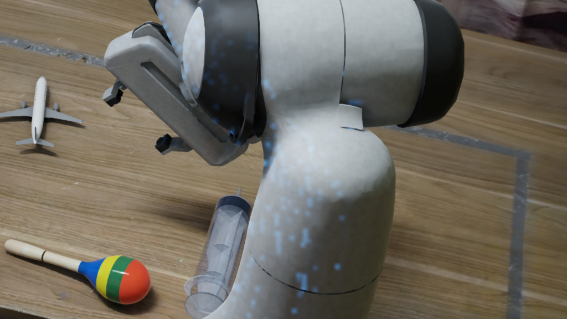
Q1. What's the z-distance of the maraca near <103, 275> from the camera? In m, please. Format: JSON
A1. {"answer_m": 1.6}

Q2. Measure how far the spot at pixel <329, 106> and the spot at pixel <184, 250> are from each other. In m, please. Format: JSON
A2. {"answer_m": 0.8}

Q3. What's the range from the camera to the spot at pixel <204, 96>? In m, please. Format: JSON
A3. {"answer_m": 1.0}

